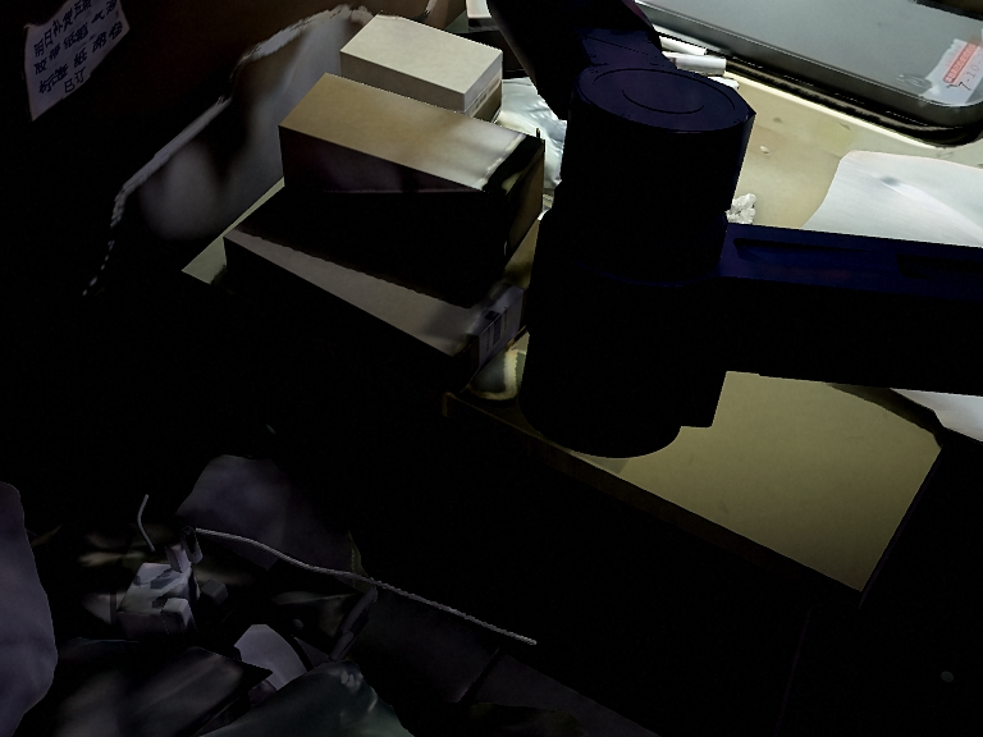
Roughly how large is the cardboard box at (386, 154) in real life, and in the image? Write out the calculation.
Actual size ≈ 21.9 cm
Edges: (283, 120), (542, 206)
Apparent size = √((542 - 283)² + (206 - 120)²) = 273 px
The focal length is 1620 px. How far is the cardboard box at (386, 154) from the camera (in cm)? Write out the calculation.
Distance = focal length · actual size / apparent size = 1620 · 21.9 / 273 = 130.0 cm
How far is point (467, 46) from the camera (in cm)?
136.6
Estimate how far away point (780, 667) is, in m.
1.261
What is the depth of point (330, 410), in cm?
137.7
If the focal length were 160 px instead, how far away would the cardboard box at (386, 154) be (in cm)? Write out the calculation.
Distance = focal length · actual size / apparent size = 160 · 21.9 / 273 = 12.8 cm
